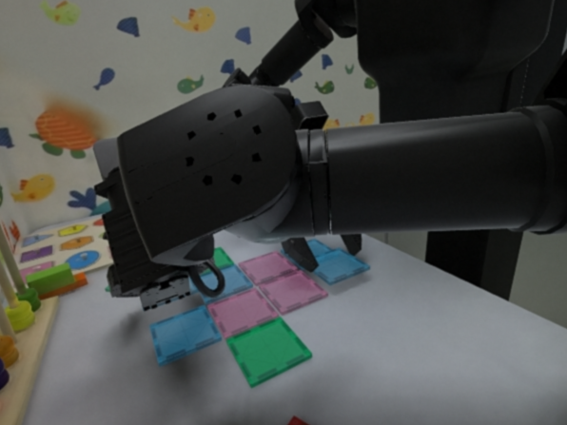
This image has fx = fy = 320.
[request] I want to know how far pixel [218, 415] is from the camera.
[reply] 30.3 cm
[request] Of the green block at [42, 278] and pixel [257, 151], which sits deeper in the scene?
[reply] the green block at [42, 278]
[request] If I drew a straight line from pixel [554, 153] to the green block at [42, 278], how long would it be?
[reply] 61.6 cm
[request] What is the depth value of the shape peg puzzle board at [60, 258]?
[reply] 62.2 cm
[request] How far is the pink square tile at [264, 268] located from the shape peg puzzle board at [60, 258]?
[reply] 41.4 cm
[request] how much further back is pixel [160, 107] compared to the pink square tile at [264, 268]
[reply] 35.0 cm
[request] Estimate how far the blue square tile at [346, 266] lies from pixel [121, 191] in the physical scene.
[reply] 34.7 cm
